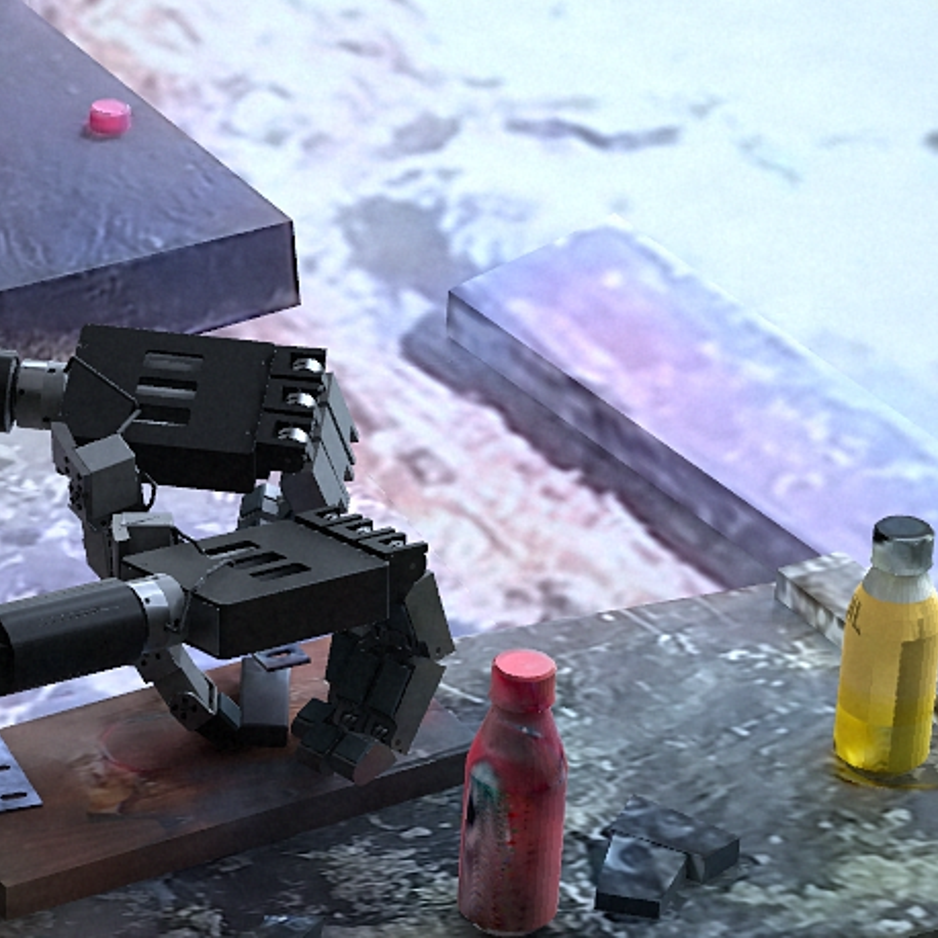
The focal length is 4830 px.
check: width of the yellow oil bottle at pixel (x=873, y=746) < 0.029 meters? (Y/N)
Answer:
N
